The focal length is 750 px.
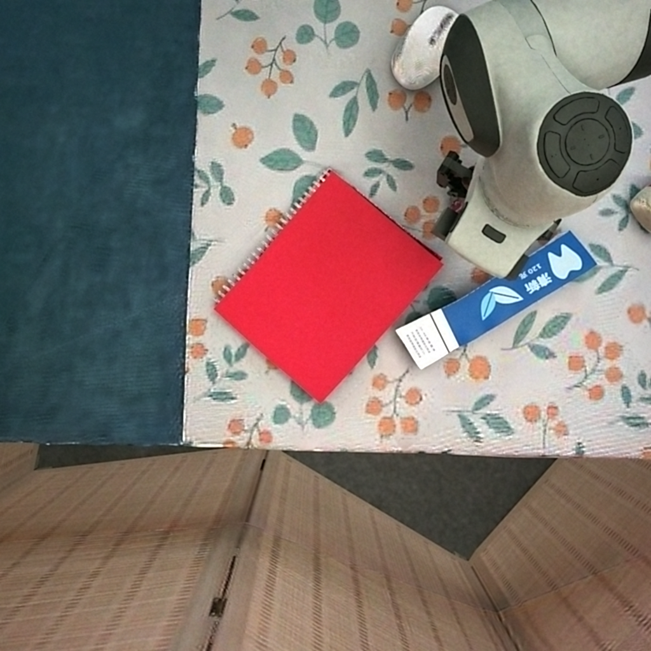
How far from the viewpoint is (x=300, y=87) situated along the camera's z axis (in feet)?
2.844

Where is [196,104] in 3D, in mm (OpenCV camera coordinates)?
(-149, -255, 867)

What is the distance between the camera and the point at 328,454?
1.612 metres

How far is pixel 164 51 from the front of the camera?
0.865 m

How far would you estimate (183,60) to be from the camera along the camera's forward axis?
866mm

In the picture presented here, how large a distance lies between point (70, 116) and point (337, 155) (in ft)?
1.020

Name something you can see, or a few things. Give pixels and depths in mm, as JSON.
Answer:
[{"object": "red spiral notebook", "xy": [368, 272], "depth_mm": 855}]

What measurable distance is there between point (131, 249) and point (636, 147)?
1.966ft

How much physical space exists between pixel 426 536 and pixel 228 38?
1.140m

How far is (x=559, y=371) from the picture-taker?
0.880 metres

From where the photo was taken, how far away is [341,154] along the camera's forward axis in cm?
86.9

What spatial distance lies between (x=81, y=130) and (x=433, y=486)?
1.077m

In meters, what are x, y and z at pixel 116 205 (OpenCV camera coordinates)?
(-0.242, -0.139, 0.869)

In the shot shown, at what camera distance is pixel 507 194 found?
598 millimetres

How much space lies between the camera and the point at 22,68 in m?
0.863
